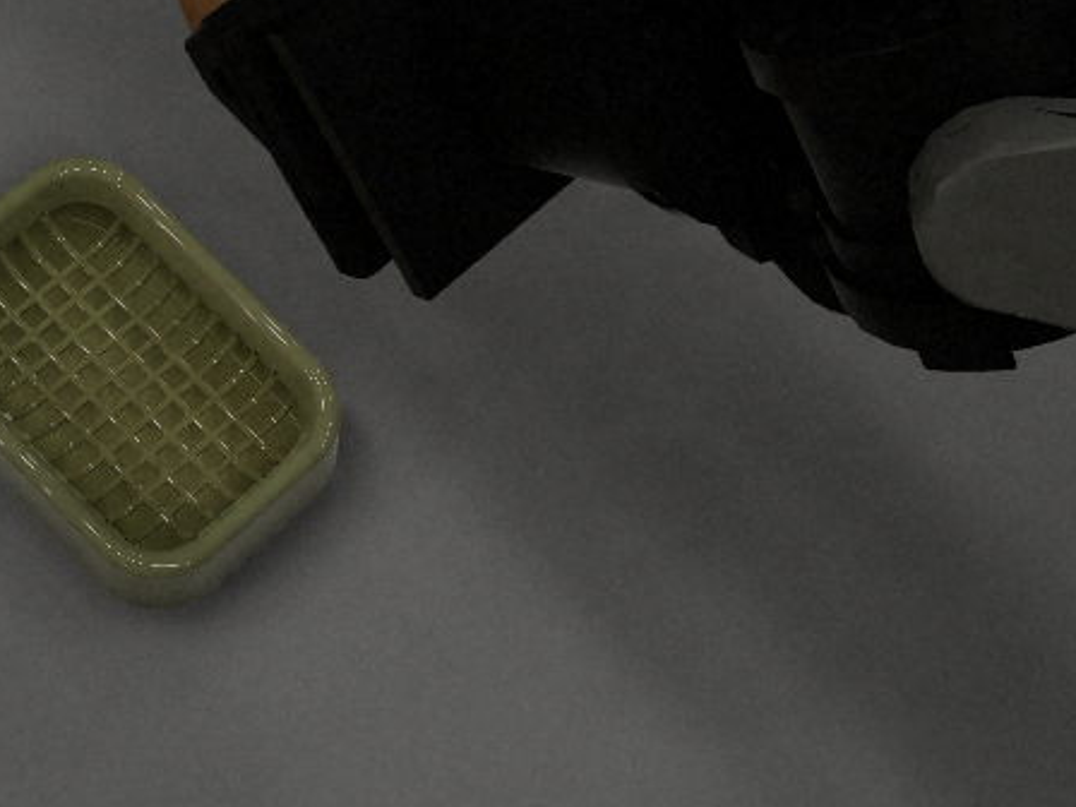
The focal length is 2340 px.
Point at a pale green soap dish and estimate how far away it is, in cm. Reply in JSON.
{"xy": [111, 416], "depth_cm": 68.4}
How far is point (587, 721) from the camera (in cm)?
67.7
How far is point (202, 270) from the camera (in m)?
0.69
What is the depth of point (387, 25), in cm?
45.5
